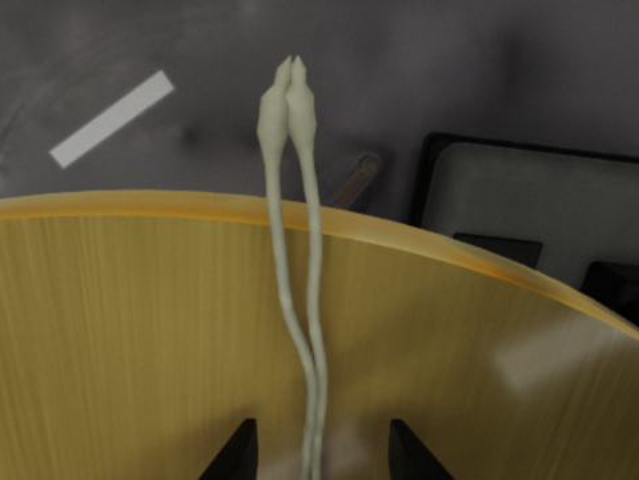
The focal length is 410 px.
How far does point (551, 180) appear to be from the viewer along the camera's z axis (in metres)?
0.646

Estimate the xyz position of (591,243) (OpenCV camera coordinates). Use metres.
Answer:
(0.451, 0.005, 0.685)

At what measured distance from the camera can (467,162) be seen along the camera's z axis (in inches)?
25.03

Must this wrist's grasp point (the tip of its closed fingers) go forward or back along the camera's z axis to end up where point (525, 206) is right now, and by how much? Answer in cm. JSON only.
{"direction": "forward", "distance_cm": 54.4}

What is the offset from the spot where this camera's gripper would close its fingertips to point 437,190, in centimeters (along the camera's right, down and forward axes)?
(19.1, -13.6, 55.8)

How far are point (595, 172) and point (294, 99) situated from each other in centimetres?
71.6

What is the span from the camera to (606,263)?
2.246ft

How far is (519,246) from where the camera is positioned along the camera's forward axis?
2.218 ft

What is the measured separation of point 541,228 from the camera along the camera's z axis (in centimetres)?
67.3

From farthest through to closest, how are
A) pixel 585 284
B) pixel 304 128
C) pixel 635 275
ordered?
pixel 585 284
pixel 635 275
pixel 304 128

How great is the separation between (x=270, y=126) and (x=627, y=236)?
786 mm

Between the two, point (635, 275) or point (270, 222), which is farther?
point (635, 275)

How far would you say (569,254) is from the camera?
2.267ft

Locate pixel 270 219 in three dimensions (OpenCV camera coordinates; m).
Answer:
(-0.012, -0.005, 0.101)

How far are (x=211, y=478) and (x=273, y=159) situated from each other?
0.226 feet

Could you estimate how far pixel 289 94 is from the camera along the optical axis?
9.0 centimetres

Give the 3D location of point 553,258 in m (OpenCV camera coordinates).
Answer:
(0.392, 0.030, 0.693)

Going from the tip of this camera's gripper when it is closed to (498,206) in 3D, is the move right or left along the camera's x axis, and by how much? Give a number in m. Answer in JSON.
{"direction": "right", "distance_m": 0.285}

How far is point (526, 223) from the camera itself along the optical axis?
670 millimetres

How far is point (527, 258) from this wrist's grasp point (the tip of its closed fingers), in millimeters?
666

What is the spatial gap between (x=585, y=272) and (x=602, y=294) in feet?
0.174

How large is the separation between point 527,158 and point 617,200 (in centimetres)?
16.2

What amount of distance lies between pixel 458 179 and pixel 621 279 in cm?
28.9

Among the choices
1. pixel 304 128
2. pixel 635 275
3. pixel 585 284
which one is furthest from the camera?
pixel 585 284

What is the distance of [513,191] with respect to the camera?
65.0cm

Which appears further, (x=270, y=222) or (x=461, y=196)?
(x=461, y=196)
